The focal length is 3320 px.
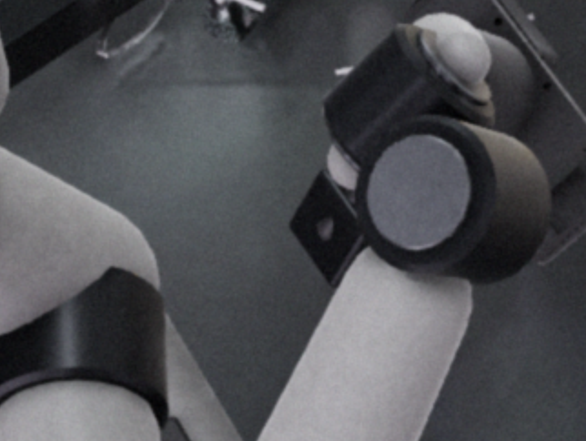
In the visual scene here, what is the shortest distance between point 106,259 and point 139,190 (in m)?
1.134

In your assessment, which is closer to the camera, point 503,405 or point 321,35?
point 503,405

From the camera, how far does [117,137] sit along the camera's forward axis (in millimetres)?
2696

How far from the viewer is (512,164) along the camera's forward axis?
133.0 cm

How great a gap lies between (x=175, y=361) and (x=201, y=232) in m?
0.275

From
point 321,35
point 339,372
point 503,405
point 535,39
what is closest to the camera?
point 339,372

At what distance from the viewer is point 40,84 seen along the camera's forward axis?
2726mm

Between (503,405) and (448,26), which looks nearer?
(448,26)

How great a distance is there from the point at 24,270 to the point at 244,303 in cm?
111.6

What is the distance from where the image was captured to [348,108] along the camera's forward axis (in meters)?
1.374

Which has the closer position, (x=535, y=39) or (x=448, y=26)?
(x=448, y=26)

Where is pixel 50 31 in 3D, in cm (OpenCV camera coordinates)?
(-19.1, -14.8, 262.1)

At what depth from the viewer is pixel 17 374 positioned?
151.0 centimetres

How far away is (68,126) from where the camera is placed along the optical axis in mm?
2704

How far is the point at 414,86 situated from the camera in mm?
1359

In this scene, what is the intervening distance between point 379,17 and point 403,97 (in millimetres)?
1380

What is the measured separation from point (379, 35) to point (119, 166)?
0.242 m

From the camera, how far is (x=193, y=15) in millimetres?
2750

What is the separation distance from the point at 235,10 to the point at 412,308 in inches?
54.14

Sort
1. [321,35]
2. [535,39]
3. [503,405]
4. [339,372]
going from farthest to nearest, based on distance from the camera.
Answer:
[321,35]
[503,405]
[535,39]
[339,372]

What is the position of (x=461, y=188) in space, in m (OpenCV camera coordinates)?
(0.066, -0.013, 1.310)

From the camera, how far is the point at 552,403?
255.1 centimetres

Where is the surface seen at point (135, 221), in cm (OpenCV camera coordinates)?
(-12.6, 0.1, 265.6)
